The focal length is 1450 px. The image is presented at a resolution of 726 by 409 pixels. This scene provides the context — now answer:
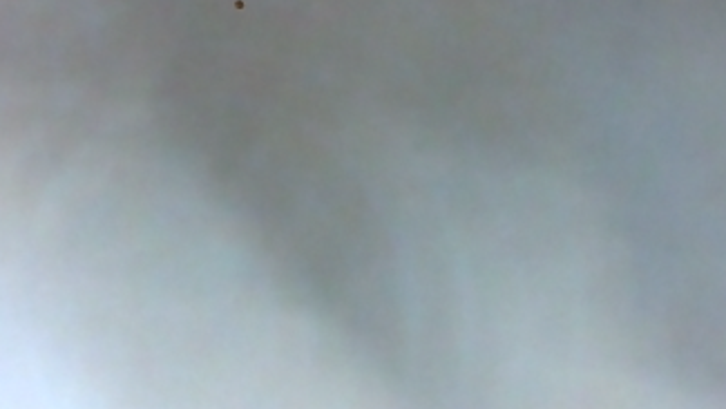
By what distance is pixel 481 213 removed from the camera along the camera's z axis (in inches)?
6.92

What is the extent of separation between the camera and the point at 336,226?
18.3 cm

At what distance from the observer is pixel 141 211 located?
19.3cm

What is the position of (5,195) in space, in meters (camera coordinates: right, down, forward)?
(-0.049, -0.001, 0.201)

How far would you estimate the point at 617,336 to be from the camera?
171mm

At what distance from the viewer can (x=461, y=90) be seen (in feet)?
0.576

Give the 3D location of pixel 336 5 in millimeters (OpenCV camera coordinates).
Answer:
(-3, -25, 181)

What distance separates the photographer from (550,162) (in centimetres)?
17.2

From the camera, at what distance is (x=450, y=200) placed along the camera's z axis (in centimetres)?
17.7

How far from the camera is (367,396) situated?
0.183 meters

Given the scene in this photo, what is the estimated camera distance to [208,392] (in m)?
0.191

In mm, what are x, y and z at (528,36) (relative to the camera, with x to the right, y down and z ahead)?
(20, -20, 172)
